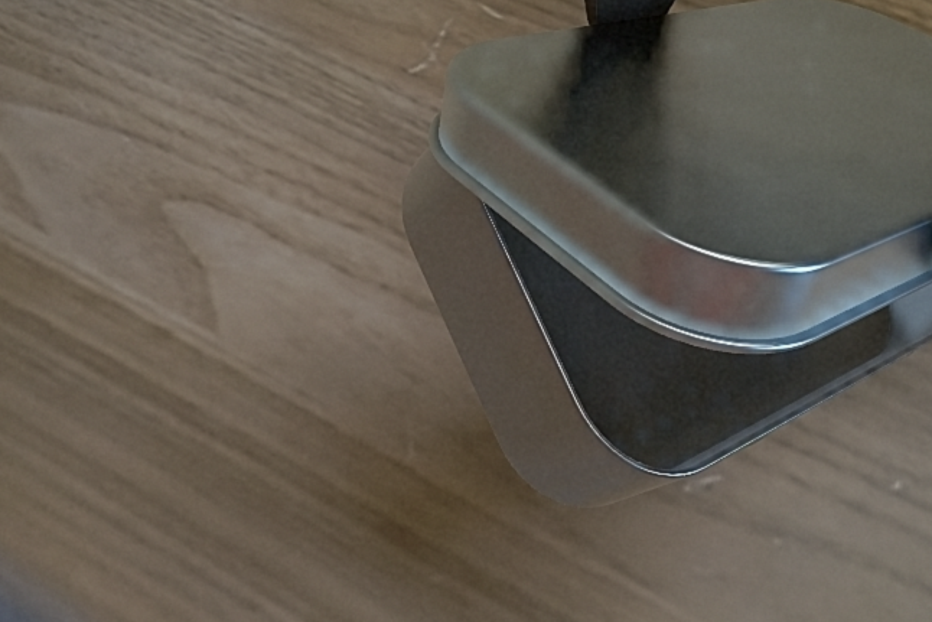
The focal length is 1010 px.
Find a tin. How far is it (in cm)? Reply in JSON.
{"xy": [567, 251], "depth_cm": 11.7}
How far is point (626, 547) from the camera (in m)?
0.223
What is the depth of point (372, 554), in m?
0.226
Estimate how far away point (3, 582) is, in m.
0.228
